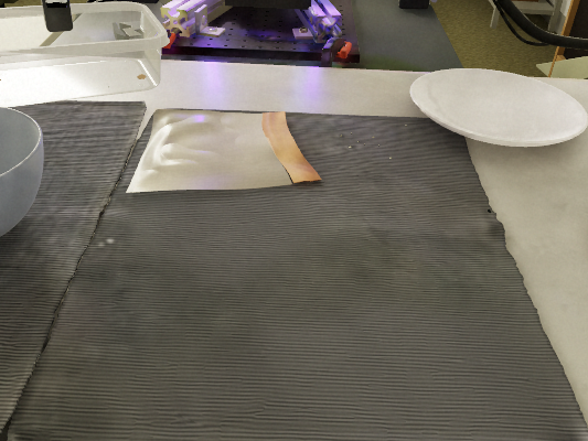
measured depth of the clear container near (34, 73) ... 467 mm
camera depth of the large white plate near (457, 100) ... 723 mm
the large white plate near (457, 100) to the clear container near (34, 73) straight line ... 468 mm
the point at (559, 247) / the point at (189, 384) distance ... 326 mm
the point at (189, 384) camera distance ... 377 mm
the point at (398, 411) distance to camera ... 366 mm
depth to the point at (220, 108) ... 702 mm
point-to-point distance the point at (381, 303)–the point at (398, 411) ... 94 mm
